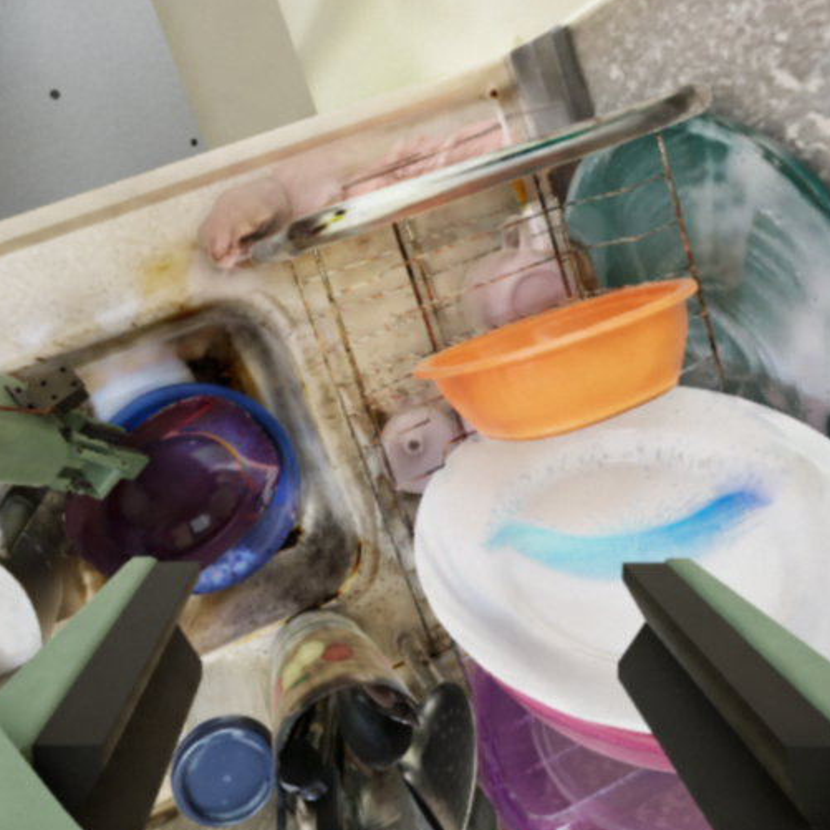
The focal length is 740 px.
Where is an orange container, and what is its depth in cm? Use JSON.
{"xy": [527, 375], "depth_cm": 36.3}
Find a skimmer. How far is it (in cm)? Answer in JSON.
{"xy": [444, 736], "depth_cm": 48.3}
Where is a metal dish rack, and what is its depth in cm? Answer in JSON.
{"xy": [294, 237], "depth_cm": 38.4}
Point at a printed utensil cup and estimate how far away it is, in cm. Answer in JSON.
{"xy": [335, 641], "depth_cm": 58.5}
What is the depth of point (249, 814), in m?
0.56
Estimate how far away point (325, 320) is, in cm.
65.1
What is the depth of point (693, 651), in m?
0.10
